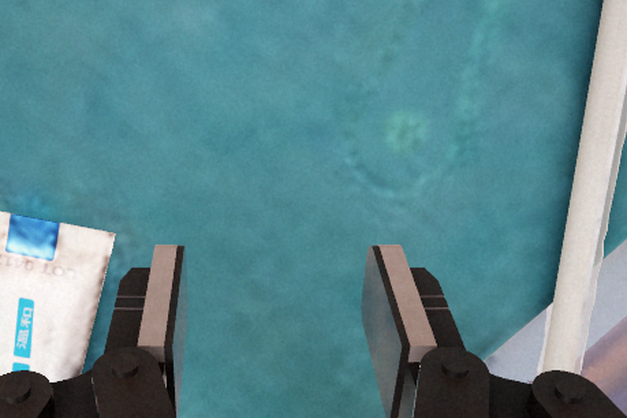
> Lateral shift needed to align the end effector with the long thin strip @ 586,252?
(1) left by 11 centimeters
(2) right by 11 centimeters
2
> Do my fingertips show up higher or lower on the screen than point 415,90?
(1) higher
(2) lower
2
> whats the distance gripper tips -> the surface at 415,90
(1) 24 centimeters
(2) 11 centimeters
2
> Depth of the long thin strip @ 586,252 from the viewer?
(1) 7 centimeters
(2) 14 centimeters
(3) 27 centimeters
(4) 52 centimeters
3
